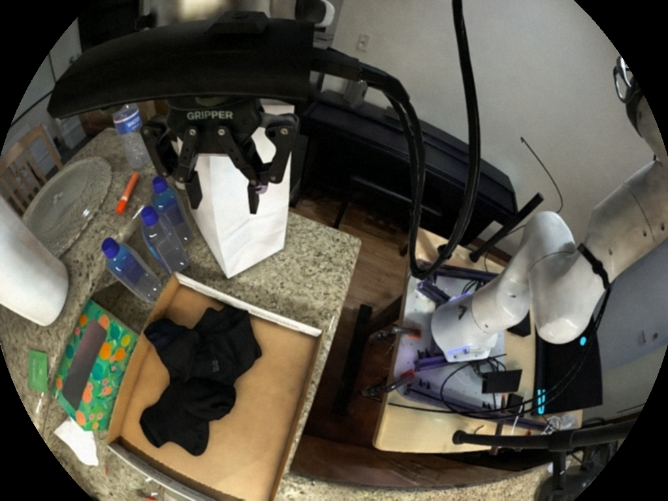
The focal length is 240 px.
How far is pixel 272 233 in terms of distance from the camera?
1.554ft

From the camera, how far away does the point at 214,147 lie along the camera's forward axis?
0.551 ft

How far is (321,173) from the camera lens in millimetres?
1843

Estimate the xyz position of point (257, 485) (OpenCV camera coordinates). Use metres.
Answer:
(-0.136, 0.419, 0.262)

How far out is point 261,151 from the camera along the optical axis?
311mm

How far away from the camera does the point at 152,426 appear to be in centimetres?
25.6

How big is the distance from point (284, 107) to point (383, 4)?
1.306 m

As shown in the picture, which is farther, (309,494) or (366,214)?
(366,214)

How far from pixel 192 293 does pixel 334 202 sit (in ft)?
5.017

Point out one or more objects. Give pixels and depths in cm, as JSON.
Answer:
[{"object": "water bottle", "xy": [173, 250], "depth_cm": 38.7}, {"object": "black sock", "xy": [182, 350], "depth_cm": 32.0}, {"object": "green floral tissue box", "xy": [100, 342], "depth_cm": 25.0}, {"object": "clear round disc", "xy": [77, 186], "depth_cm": 32.1}]

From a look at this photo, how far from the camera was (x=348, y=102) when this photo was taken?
3.948 ft

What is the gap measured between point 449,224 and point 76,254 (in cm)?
216.9

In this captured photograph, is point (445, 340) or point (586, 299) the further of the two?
point (445, 340)

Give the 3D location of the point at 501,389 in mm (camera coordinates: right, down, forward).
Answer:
(501, 415, 507)

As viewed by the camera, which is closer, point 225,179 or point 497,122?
point 225,179

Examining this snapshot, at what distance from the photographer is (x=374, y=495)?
289mm

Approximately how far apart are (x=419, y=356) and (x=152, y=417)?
61.1 cm

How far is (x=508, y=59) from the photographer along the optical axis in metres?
0.778
